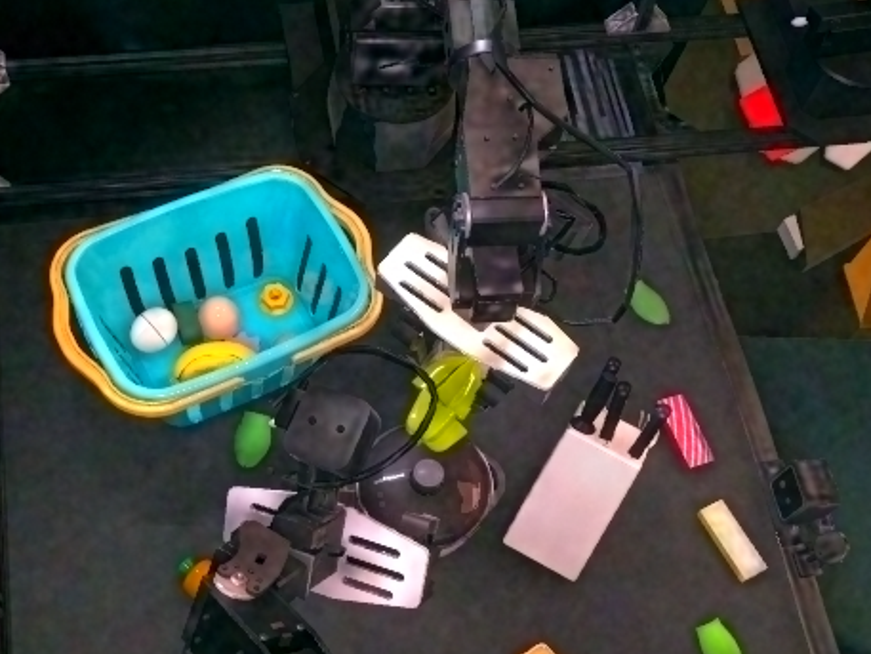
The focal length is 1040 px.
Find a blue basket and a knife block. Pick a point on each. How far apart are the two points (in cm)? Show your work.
Blue basket: pixel (143, 235), depth ≈ 93.4 cm
Knife block: pixel (587, 490), depth ≈ 89.1 cm
Offset across the image ≈ 45.5 cm
Depth offset = 93.4 - 89.1 = 4.3 cm
Distance = √(offset across the image² + depth offset²) = √(45.5² + 4.3²) = 45.7 cm
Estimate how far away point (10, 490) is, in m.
0.951
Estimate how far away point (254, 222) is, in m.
1.088
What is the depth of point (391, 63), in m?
0.995
